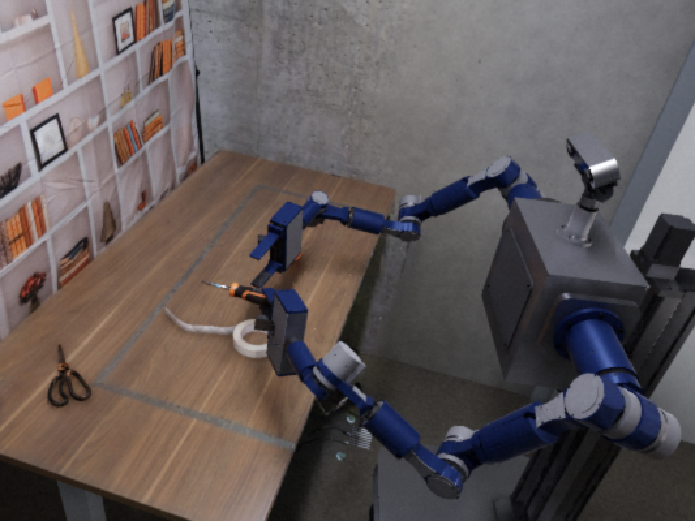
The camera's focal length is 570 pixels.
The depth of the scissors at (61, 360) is 1.28 meters.
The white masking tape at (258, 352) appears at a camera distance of 1.37 meters.
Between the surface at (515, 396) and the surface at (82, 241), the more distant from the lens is the surface at (515, 396).
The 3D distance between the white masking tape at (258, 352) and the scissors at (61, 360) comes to 0.44 meters.
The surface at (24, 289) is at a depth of 1.33 meters.
